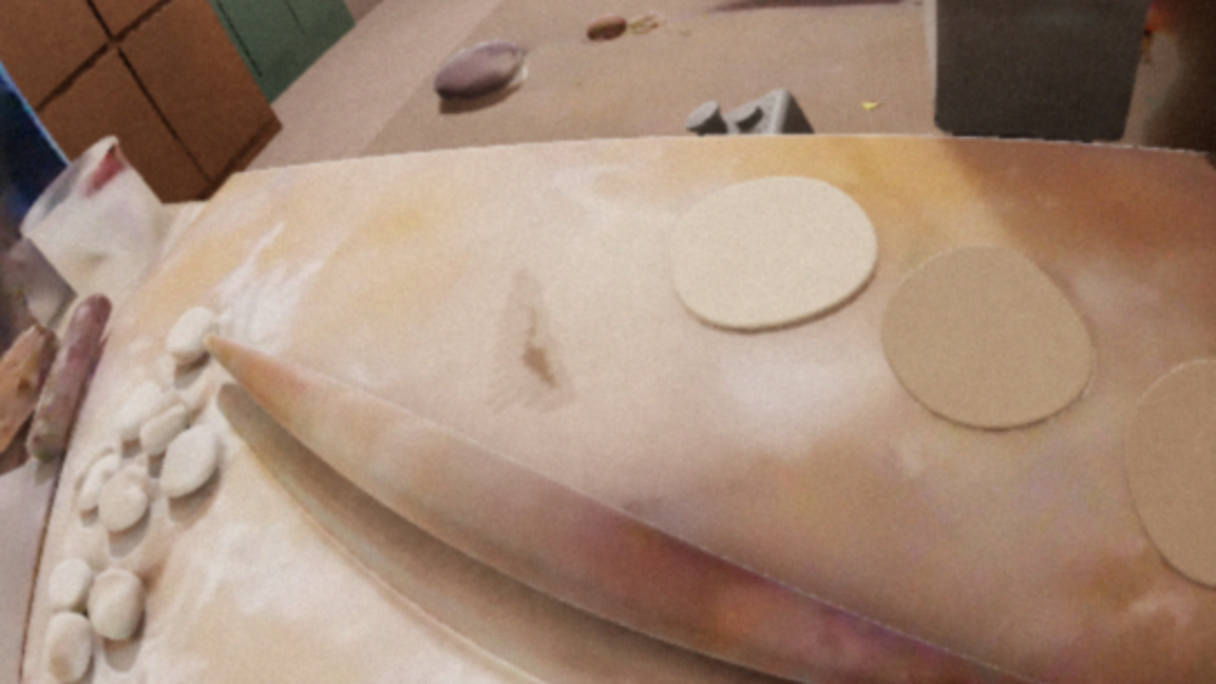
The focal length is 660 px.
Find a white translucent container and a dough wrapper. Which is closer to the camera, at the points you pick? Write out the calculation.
White translucent container: at (92, 197), depth ≈ 35.9 cm
Dough wrapper: at (754, 273), depth ≈ 22.8 cm
Comparison: 22.8 < 35.9
Closer to the camera: dough wrapper
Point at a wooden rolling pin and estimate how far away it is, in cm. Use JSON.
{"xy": [457, 481], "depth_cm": 16.5}
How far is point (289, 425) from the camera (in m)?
0.206
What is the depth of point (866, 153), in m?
0.260
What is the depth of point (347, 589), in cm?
18.1
